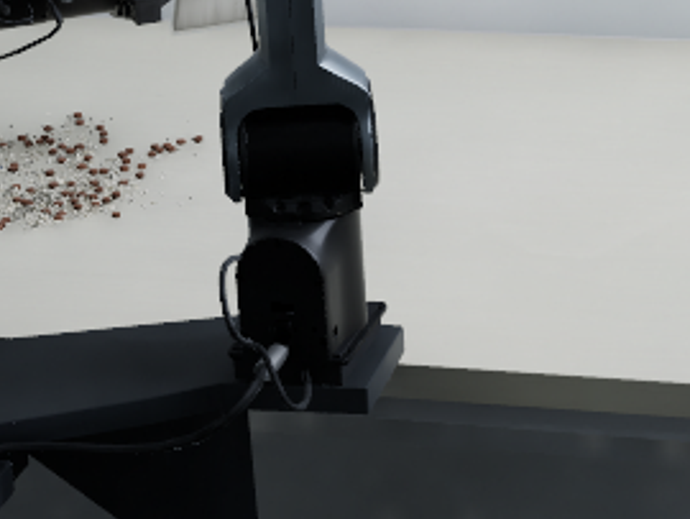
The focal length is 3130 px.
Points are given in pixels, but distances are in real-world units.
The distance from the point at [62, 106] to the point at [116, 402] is 0.7 meters.
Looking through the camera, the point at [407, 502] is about 2.9 meters away.
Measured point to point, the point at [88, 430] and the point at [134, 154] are 0.5 meters apart.
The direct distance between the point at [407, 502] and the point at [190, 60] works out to 0.5 meters.
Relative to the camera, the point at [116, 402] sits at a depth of 2.0 meters.
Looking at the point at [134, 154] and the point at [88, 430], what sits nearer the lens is the point at [88, 430].
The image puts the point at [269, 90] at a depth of 1.9 meters.
